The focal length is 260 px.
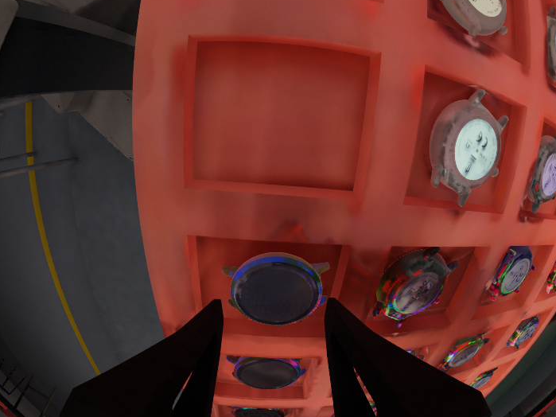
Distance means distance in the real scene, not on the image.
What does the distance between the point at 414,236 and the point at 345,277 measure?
3.6cm

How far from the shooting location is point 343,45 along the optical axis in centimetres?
7.8

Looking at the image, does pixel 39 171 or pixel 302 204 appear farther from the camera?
pixel 39 171

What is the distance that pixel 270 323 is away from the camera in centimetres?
12.2

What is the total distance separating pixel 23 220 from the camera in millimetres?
1048

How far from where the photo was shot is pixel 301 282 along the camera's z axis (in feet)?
0.368

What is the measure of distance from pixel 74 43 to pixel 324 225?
17.83 inches

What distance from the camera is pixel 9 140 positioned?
0.862 meters

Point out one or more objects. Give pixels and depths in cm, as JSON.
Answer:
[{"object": "round watch", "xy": [259, 282], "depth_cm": 11.2}]

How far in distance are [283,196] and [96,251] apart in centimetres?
139.9

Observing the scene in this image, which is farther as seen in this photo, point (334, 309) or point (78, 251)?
point (78, 251)

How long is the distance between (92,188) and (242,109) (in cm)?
121.5

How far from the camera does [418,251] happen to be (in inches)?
4.63

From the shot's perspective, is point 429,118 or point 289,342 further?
point 289,342

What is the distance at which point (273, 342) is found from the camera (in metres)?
0.128

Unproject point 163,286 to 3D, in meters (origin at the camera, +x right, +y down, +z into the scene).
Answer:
(-0.054, 0.037, 0.112)

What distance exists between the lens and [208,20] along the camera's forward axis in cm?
7.1

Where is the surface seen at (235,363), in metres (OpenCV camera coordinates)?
(-0.026, 0.096, 0.142)
